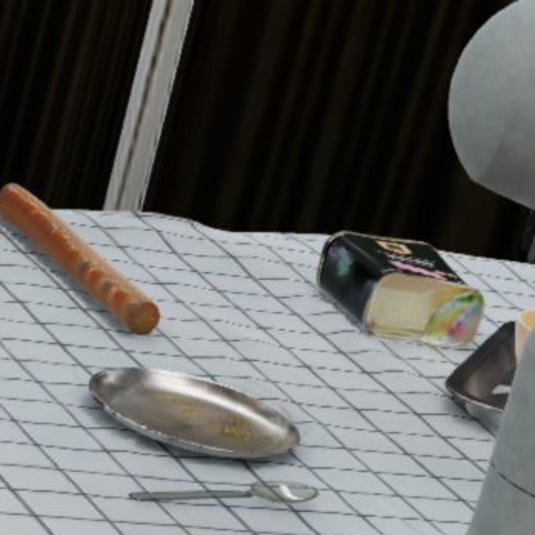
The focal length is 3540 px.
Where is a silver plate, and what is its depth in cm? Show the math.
Pixel: (186, 409)
Endpoints: (89, 387), (299, 440)
Size in pixels = √((299 - 89)² + (440 - 387)²) = 217 px
Real size ≈ 13.8 cm
Depth = focal length · real size / size in pixels = 3540 · 13.8 / 217 = 225.1 cm
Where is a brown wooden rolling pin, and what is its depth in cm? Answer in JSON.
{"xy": [62, 251], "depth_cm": 249.1}
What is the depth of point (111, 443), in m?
2.176
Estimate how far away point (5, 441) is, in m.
2.127
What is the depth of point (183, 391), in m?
2.305
